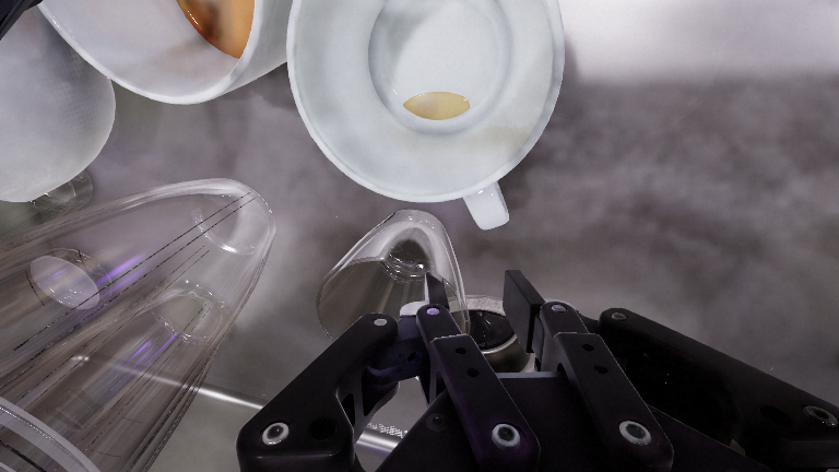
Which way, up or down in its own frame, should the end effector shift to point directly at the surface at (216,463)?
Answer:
Down
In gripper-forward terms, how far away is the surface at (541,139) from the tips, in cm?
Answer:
Approx. 3.8cm
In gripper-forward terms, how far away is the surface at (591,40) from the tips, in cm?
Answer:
Approx. 2.3cm
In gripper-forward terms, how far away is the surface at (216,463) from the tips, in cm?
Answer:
Approx. 7.2cm
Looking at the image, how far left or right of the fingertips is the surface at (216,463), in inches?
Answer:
7.5in to the left
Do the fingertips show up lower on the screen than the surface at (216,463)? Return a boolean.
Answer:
False
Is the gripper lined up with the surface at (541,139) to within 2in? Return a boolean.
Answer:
False
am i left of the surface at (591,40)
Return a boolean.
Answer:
True
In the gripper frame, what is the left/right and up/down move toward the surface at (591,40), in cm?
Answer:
5.5cm to the right, then 11.5cm up
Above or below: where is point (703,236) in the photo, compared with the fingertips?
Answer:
Above
